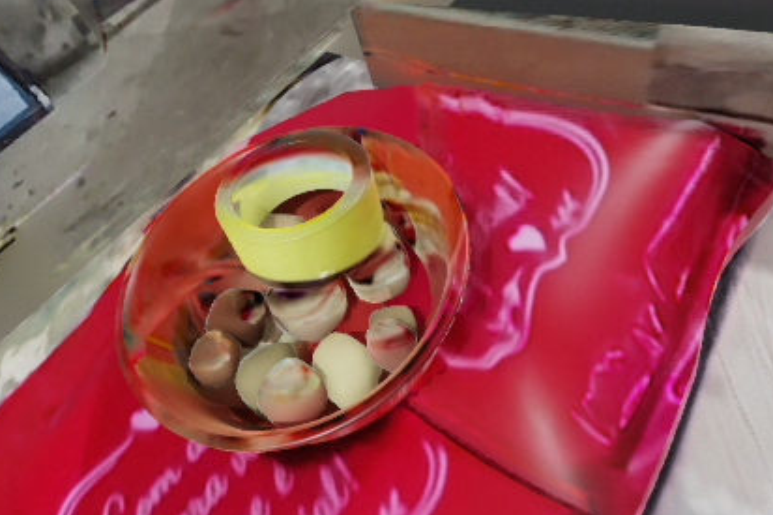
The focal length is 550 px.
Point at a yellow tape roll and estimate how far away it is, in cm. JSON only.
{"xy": [251, 193], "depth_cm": 37.0}
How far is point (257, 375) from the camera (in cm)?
33.1
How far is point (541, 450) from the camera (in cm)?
29.3
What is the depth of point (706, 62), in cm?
34.7
